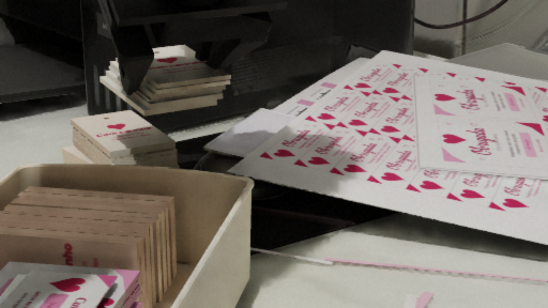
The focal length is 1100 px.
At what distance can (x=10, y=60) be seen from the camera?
3.545ft

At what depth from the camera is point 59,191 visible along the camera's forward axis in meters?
0.64

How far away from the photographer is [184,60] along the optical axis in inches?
28.43

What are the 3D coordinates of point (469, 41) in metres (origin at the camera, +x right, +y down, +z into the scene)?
(0.222, -0.128, 1.252)

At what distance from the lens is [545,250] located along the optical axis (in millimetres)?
690

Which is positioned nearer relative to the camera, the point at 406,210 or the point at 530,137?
the point at 406,210

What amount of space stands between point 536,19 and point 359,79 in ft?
1.09

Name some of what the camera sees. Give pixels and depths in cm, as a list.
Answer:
- pink printed sheets [459,116]: 84.1 cm

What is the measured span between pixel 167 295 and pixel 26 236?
88 mm

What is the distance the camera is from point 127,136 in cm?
78.2

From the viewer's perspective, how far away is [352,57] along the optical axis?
1.03 m

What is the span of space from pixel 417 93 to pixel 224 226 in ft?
1.20

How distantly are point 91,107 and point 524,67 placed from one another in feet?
1.28

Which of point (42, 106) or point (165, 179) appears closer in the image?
point (165, 179)

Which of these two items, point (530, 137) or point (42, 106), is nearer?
point (530, 137)

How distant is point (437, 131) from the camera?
81.1 cm

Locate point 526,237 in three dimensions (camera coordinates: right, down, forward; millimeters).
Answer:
(153, 51, 668)

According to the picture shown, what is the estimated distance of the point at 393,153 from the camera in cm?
77.3
